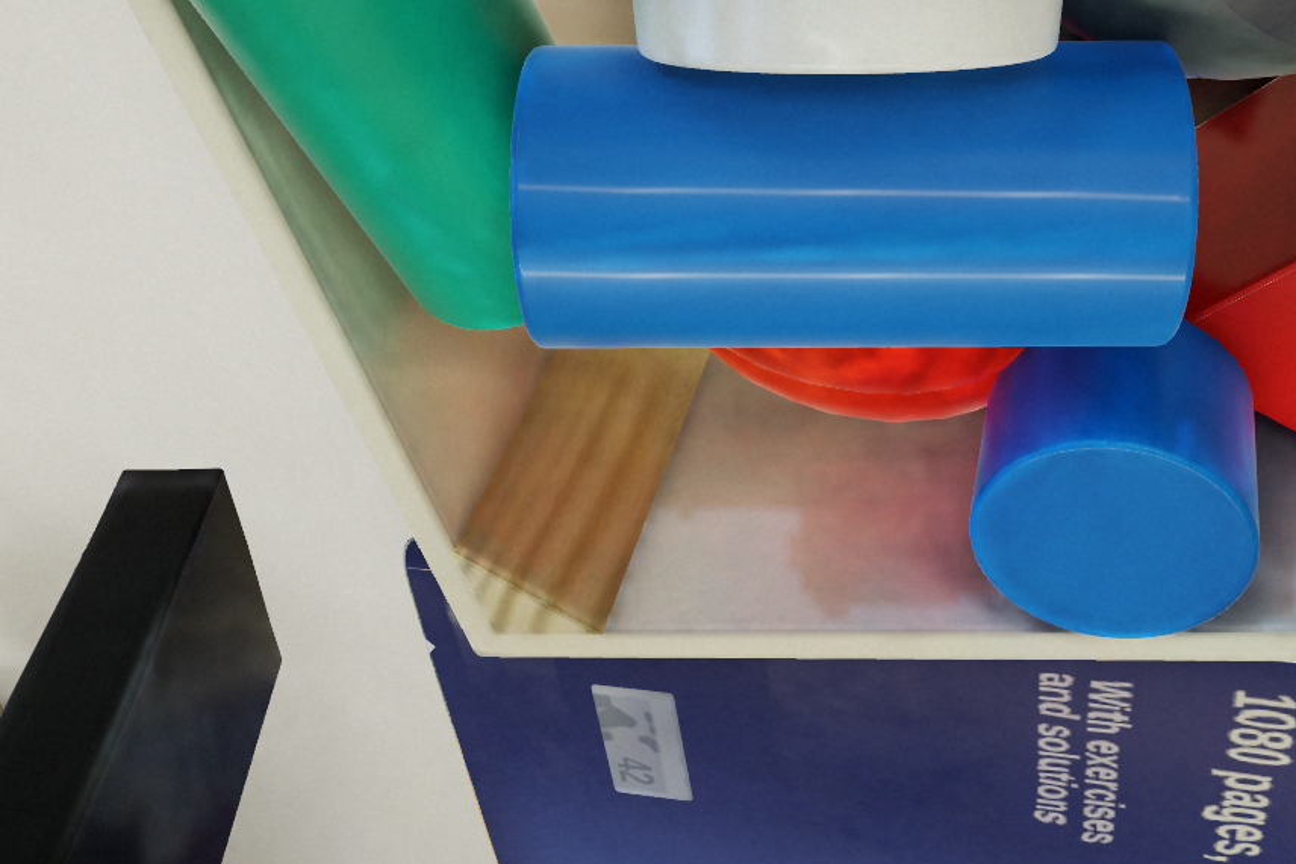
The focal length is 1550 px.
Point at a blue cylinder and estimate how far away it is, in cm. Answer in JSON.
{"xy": [1078, 491], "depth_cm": 15.7}
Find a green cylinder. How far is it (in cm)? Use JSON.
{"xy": [385, 67], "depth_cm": 14.3}
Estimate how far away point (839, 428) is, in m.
0.210
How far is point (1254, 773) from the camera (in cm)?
21.0
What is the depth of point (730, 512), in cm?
20.2
